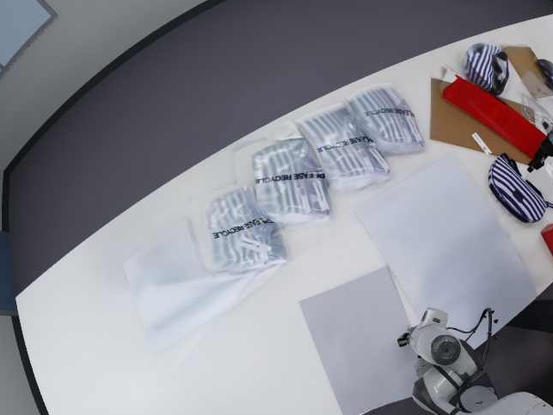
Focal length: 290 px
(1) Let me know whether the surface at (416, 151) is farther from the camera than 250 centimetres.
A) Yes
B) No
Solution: B) No
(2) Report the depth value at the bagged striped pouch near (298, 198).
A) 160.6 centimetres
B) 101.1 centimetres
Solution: B) 101.1 centimetres
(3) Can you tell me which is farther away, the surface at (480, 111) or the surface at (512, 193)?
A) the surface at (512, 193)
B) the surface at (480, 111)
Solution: B) the surface at (480, 111)
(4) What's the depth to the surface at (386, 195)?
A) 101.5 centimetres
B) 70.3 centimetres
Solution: A) 101.5 centimetres
